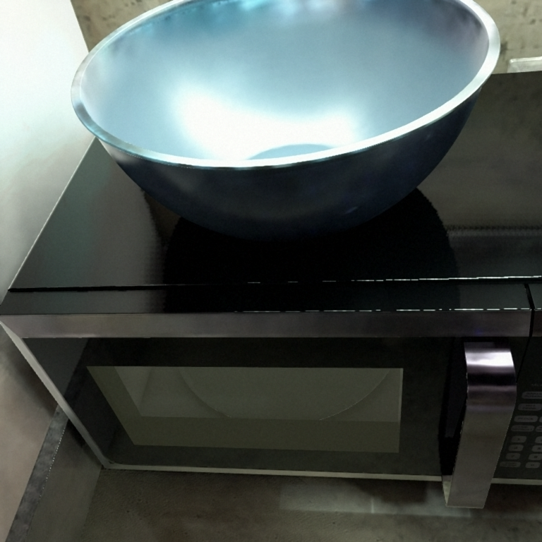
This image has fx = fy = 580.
Operator: Identify whichever of point (356, 164) and point (99, 204) lies farther from the camera.
Robot: Looks like point (99, 204).
Operator: Tell me how far into the scene point (490, 98) sits, measured from the camera.
Robot: Depth: 0.559 m.
Operator: How long would a straight line from point (490, 98) to point (509, 215) be?
Robot: About 0.178 m.
Operator: At what distance from the camera does point (149, 483) appear?
Robot: Close to 0.624 m.
Operator: Which is farther away in this picture, point (509, 215) or point (209, 111)?
Robot: I'd go with point (209, 111).
